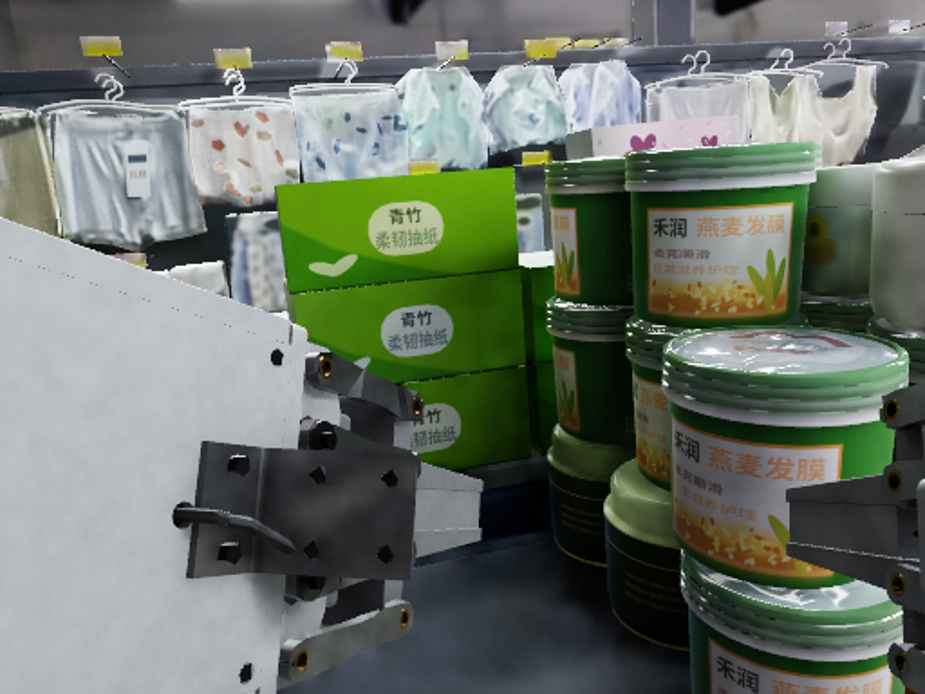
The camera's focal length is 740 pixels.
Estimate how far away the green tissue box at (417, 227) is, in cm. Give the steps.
Actual size: about 18.8 cm
Opposite edges: (280, 239), (516, 220)
Apparent size = sqrt((516 - 280)^2 + (239 - 220)^2) = 237 px
Depth = focal length * actual size / apparent size = 740 * 18.8 / 237 = 58.7 cm
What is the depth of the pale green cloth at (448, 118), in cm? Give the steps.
Actual size: about 20.8 cm
Opposite edges: (406, 120), (485, 117)
Apparent size = sqrt((485 - 406)^2 + (120 - 117)^2) = 79 px
Depth = focal length * actual size / apparent size = 740 * 20.8 / 79 = 194.8 cm
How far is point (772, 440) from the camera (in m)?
0.287
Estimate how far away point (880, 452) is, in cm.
29.3
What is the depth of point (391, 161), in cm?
190.8
